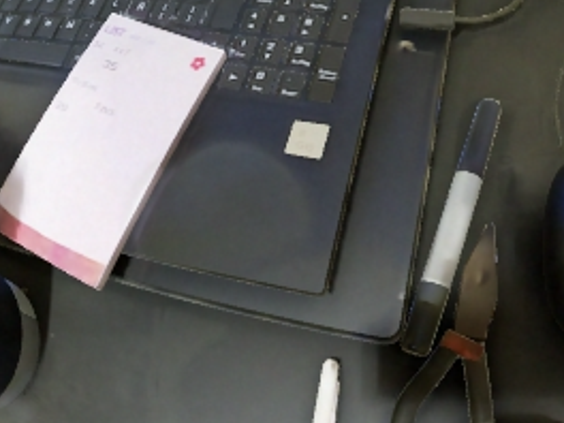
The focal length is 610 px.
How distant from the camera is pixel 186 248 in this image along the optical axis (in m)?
0.288

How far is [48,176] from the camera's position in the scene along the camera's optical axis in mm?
311

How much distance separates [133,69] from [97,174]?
0.202 ft

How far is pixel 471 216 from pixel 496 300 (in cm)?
4.3

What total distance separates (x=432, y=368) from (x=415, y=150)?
10.7cm

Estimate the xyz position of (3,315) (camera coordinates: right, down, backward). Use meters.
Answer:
(-0.143, 0.054, -0.289)

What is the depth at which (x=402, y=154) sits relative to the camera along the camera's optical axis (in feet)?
0.977

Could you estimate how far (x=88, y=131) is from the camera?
31.5cm

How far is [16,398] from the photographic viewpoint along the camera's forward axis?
31.1 cm

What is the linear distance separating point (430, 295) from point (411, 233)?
0.102ft

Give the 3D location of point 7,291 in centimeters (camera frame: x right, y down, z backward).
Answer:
(-14.7, 4.4, -30.4)

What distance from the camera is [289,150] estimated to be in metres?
0.294

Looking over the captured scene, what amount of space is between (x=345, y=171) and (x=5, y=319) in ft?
0.614

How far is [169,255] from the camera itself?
11.36 inches

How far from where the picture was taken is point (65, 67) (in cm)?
34.2

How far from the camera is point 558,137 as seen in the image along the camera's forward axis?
296 mm

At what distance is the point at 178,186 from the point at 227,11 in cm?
10.5

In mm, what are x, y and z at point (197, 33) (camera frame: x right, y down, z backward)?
(-49, -97, -330)
